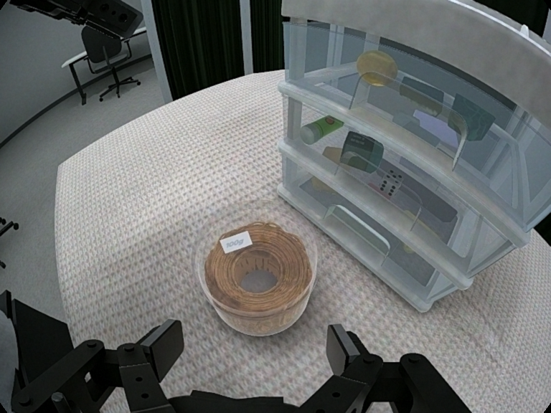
Q1. How far does the arm still need to advance before the fingertips are even with the surface at column 48, row 325? A rough figure will do.
A1. The surface at column 48, row 325: 9cm.

Q2. How far does the arm still need to advance before the fingertips are even with the surface at column 374, row 252? A rough figure will do.
A2. The surface at column 374, row 252: 9cm.

Q3. How far does the arm still need to advance before the fingertips are even with the surface at column 397, row 292? A rough figure will do.
A3. The surface at column 397, row 292: 7cm.

Q4. what's the in-plane offset to the surface at column 48, row 325 from the tool tip's line
A rough figure will do.
A4. That's 35cm left and 11cm down.

Q5. Estimate how far the surface at column 397, row 292 sits to the left or right of the gripper tips. A rough figure will do.
A5. Close to 13cm right.

Q6. Tell me the sideways offset of the surface at column 374, row 252 relative to the end effector. A rough figure will do.
A6. I'd say 11cm right.

